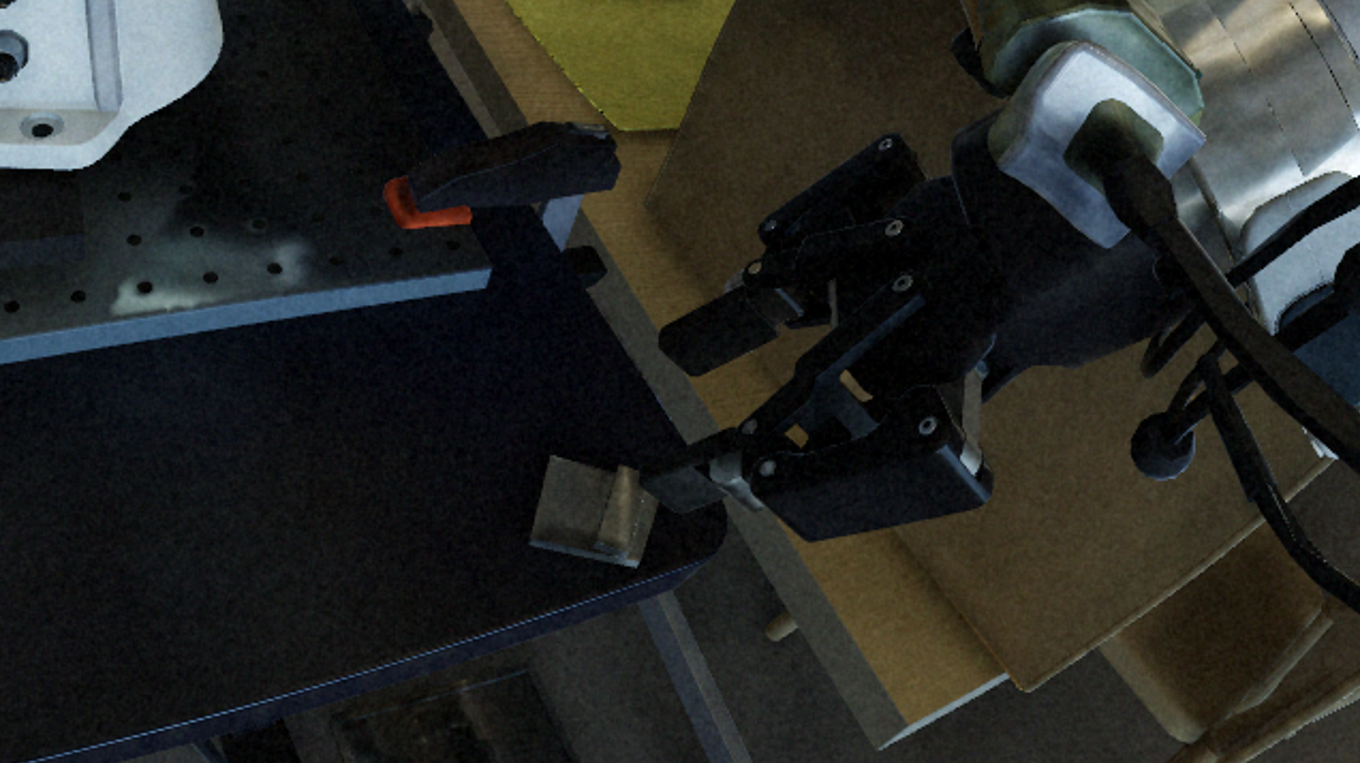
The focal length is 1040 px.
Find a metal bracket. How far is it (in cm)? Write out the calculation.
Location: (569, 509)
Endpoints: (539, 496), (652, 521)
Size in the image = sqrt((652 - 539)**2 + (521 - 496)**2) = 116 px
Real size ~ 4.2 cm
Distance = focal length * real size / size in the image = 1040 * 4.2 / 116 = 37.7 cm
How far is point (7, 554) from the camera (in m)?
0.27
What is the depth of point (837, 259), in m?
0.31
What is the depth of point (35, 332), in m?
0.31
